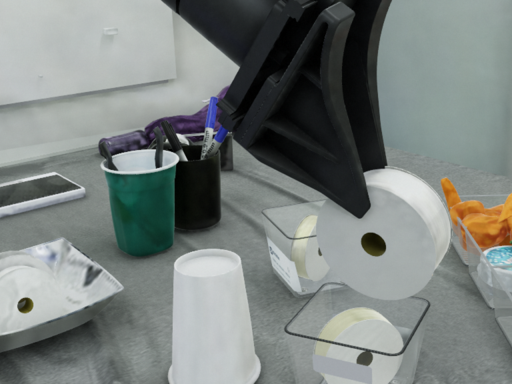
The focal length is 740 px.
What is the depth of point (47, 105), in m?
1.40
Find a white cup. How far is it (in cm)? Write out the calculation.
Position in the image: (207, 309)
Opposite edges: (172, 316), (250, 316)
Apparent span = 250 - 172 = 78 px
Real span ≈ 6.9 cm
Distance from the camera = focal length · real span / apparent span = 740 · 6.9 / 78 = 65.5 cm
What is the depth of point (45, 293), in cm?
74.8
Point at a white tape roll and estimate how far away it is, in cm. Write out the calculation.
Position in the image: (373, 265)
Opposite edges: (334, 273), (439, 197)
Apparent span = √((439 - 334)² + (273 - 197)²) = 130 px
Real span ≈ 8.1 cm
Distance from the camera = focal length · real span / apparent span = 740 · 8.1 / 130 = 46.1 cm
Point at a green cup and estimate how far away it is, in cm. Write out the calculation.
Position in the image: (148, 209)
Opposite edges: (137, 150), (158, 252)
Apparent span = √((158 - 137)² + (252 - 150)²) = 104 px
Real span ≈ 14.3 cm
Distance from the camera = focal length · real span / apparent span = 740 · 14.3 / 104 = 101.8 cm
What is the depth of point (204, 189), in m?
1.01
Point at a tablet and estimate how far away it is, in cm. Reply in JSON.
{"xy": [37, 195], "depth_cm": 115.2}
